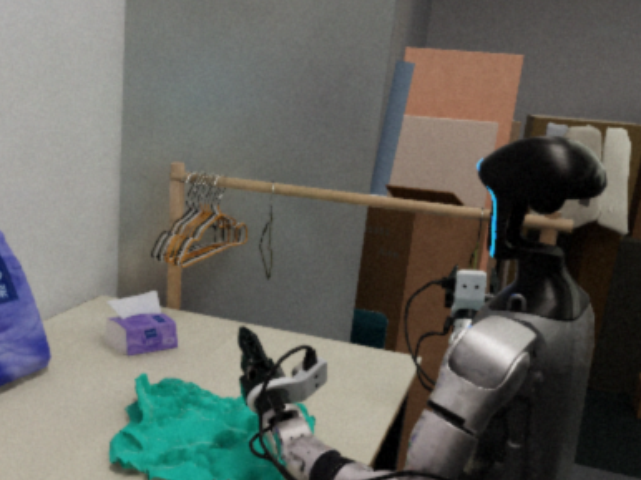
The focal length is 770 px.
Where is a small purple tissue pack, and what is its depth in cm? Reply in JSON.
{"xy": [138, 311], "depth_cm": 157.4}
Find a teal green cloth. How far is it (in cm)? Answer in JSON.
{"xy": [200, 457], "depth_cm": 110.7}
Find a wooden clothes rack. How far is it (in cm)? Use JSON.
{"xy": [474, 215], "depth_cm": 156.3}
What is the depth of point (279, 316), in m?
2.245
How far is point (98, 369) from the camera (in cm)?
145.1
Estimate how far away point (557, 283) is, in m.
0.902
